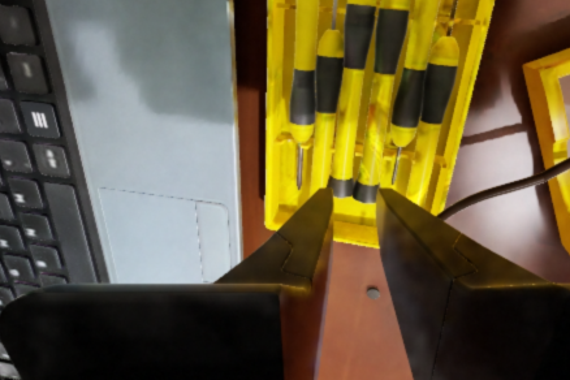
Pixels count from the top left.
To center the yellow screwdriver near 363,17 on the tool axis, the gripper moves 5 mm right and 51 mm up.
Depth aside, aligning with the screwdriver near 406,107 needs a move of 22 mm right and 20 mm up.
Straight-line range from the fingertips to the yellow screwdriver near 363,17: 66 mm.
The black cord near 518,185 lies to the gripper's right.
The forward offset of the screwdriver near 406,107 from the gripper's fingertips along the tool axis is 38 mm.
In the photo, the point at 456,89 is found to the right of the gripper.
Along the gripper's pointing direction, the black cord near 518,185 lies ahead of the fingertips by 19 mm.
